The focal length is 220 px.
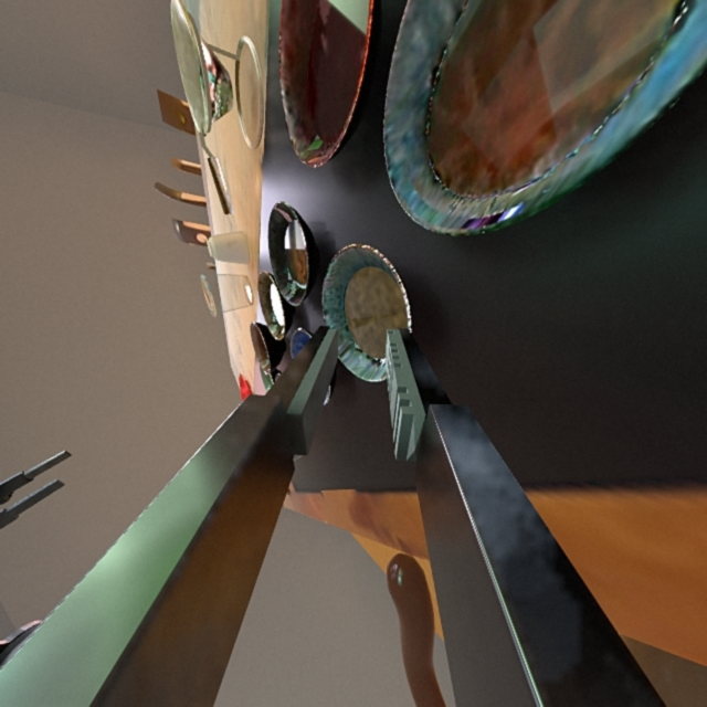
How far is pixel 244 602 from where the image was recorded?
1.06 inches

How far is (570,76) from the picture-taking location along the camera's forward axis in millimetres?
57

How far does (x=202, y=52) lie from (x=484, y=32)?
0.773ft

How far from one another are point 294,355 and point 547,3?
25.2cm

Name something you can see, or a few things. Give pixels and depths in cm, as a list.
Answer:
- clear glass cup (236, 291): 39.4 cm
- brown glazed bowl (270, 348): 30.7 cm
- black glazed bowl (292, 232): 20.0 cm
- dark red container (336, 78): 11.5 cm

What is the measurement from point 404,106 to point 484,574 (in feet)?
0.44

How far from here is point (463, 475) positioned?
24 mm

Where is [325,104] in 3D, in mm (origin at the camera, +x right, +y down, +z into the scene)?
(-16, -145, 126)

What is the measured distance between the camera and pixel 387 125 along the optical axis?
0.09 m

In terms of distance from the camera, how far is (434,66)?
79 mm

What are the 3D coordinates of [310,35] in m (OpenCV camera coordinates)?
(-0.024, -0.176, 0.121)

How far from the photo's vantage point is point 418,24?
7.3cm

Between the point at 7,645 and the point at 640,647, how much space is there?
774 mm

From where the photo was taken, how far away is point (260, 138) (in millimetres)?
225

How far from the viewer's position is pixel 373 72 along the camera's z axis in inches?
3.81

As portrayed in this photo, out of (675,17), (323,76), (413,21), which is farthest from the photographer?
(323,76)

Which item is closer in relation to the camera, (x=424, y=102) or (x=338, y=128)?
(x=424, y=102)

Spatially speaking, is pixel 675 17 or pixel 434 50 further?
pixel 434 50
